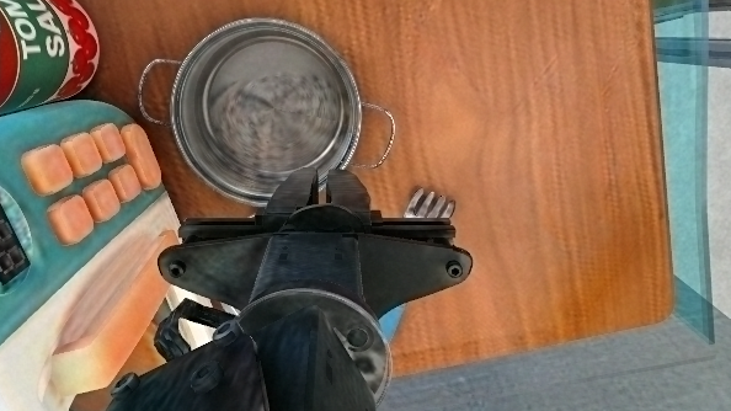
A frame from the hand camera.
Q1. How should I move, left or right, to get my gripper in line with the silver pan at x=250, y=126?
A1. Left

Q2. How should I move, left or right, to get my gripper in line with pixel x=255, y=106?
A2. Left

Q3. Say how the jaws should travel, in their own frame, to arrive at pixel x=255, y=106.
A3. Left by 4.1 cm, up by 3.1 cm, forward by 6.2 cm

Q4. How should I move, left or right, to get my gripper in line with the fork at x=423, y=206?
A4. Right

